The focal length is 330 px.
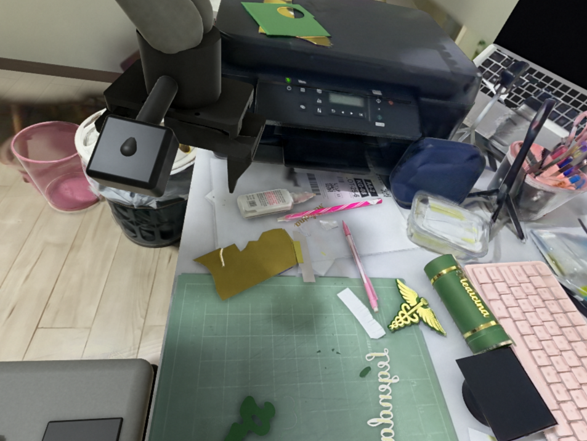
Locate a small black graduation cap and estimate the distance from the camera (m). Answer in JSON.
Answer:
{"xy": [485, 390], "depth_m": 0.344}

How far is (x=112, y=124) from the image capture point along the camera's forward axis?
0.200 metres

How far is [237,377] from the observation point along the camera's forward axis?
34.4cm

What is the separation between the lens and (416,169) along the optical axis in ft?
1.671

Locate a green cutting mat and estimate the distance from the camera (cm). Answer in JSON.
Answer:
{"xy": [209, 382], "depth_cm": 33.6}

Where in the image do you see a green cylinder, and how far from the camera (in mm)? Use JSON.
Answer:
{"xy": [443, 275], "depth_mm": 433}

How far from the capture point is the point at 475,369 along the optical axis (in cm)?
35.8

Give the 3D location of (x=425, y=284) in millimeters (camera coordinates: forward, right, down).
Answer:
(466, 187, 89)

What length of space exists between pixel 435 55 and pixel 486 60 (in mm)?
355

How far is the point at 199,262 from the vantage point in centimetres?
41.9

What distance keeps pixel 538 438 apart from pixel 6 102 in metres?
2.279

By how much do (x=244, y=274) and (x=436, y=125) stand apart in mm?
380

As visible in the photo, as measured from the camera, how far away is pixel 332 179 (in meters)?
0.571

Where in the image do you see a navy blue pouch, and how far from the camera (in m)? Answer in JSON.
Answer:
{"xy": [453, 179], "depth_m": 0.518}

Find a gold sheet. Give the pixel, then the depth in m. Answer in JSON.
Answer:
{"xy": [228, 277], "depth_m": 0.412}

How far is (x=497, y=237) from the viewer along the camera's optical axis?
1.821 feet

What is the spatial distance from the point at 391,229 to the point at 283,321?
0.236 metres

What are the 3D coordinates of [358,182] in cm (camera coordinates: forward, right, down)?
(57.9, 11.5, -6.7)

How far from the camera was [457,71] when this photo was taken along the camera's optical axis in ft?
1.551

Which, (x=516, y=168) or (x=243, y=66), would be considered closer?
(x=243, y=66)

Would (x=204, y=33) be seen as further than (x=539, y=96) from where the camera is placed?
No

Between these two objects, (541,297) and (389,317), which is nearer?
(389,317)

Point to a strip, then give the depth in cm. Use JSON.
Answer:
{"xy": [300, 254], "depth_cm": 45.4}
